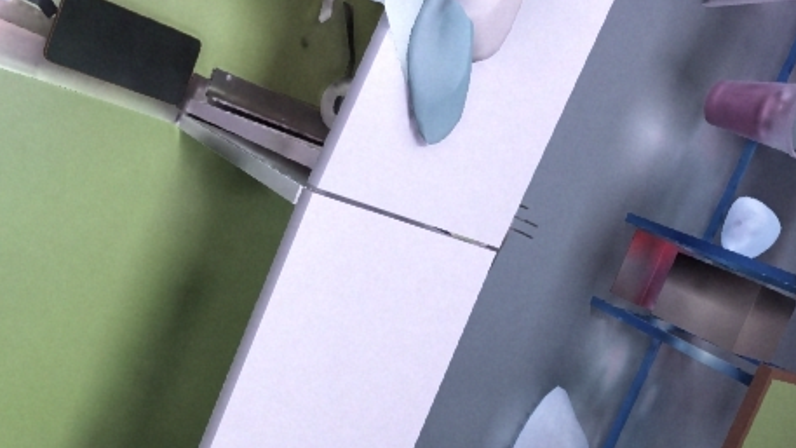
How much is the width of the dark flat slab at (157, 51)?

The real width of the dark flat slab at (157, 51) is roughly 8.7 centimeters.

Range to the dark flat slab at (157, 51)?

From where the picture was taken, the dark flat slab at (157, 51) is about 86.1 centimeters away.

